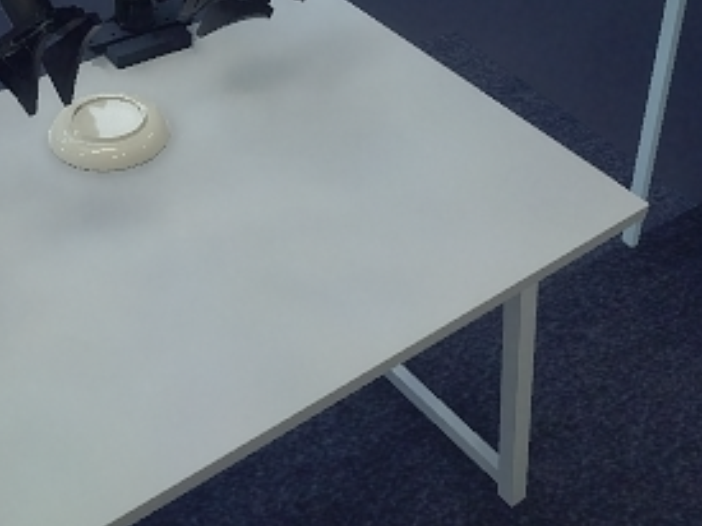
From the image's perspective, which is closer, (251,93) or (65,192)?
(65,192)

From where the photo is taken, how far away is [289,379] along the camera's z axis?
1.291 m

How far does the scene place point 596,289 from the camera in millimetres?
2512

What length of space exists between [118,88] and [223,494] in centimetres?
80.9

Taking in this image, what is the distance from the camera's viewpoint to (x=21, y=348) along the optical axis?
1307mm

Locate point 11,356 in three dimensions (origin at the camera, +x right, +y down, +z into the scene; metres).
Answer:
(-0.412, 0.113, 1.297)

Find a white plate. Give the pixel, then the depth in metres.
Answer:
[113, 128], 1.591 metres

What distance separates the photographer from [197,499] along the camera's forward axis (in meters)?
2.041

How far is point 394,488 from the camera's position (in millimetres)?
2079

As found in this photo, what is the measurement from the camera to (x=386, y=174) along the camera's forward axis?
1588mm

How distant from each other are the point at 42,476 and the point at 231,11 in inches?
32.54

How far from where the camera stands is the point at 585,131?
2.974m

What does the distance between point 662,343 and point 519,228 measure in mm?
1022

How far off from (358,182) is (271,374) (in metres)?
0.390

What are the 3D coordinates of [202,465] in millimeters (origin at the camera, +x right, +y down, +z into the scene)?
(-165, 227, 1194)

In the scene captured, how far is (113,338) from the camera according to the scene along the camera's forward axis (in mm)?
1326

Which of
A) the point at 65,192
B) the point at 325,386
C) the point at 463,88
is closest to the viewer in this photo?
the point at 325,386

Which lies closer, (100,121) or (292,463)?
(100,121)
